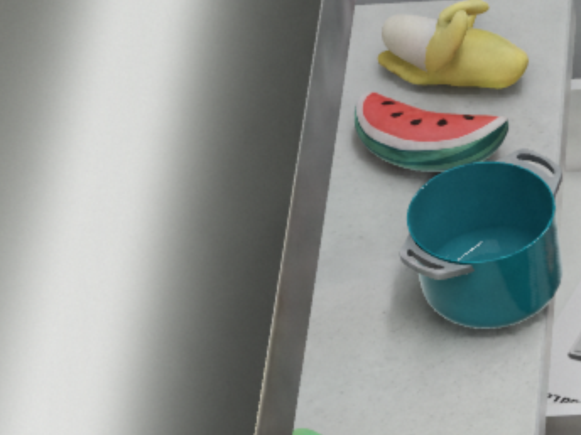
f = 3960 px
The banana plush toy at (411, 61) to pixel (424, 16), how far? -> 0.09 metres
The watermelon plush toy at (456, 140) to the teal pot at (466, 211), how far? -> 0.08 metres
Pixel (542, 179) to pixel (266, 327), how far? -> 0.91 metres
